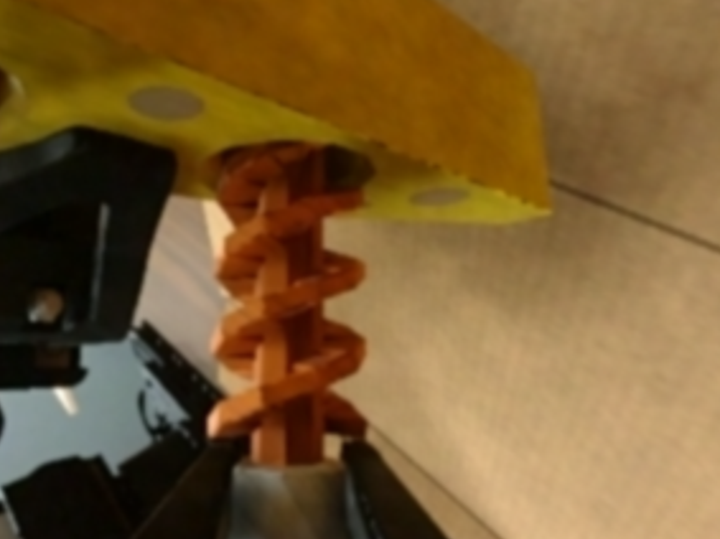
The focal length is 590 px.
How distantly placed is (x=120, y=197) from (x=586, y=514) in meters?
0.188

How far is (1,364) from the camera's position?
0.129 m

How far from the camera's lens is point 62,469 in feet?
1.222

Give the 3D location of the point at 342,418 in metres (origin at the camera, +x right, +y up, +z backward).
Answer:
(-0.004, -0.022, -0.089)

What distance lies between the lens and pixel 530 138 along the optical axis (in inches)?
4.92

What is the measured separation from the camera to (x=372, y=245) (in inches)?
8.82

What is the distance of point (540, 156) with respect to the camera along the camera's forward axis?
0.128 m

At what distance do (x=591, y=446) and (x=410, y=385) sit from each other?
0.257ft

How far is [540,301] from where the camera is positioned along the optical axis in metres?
0.177

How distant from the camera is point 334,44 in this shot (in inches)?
3.14

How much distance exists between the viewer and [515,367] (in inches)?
7.80

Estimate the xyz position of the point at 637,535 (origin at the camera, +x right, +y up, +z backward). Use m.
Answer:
(0.081, -0.080, -0.194)
